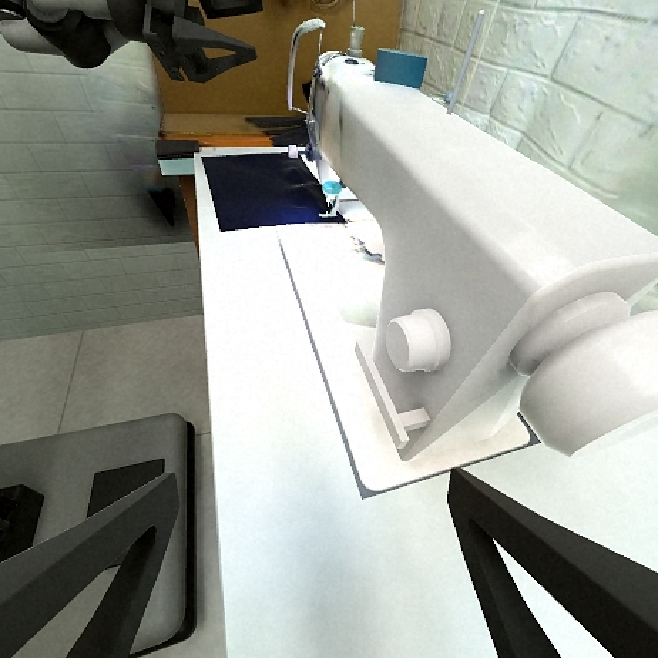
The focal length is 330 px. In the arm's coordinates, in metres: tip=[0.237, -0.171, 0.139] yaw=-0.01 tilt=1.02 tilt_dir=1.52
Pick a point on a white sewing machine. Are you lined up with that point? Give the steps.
White sewing machine: at (536, 228)
Spot straight below the gripper: (299, 557)
Error right in the image ≈ 0.102 m
Error up in the image ≈ 0.102 m
Image right, in the arm's axes = (cos(yaw), sin(yaw)) = (cos(-0.01), sin(-0.01)) = (1.000, -0.010)
Image up, in the arm's axes = (-sin(yaw), cos(yaw)) = (0.010, 1.000)
Move = error right × image right + error up × image up = 0.102 × (1.000, -0.010) + 0.102 × (0.010, 1.000) = (0.103, 0.101) m
New position = tip + move = (0.237, -0.171) + (0.103, 0.101) = (0.340, -0.070) m
Length of the move = √(0.103² + 0.101²) = 0.144 m
Lined up (within 0.02 m)? 0.144 ≥ 0.02, so no
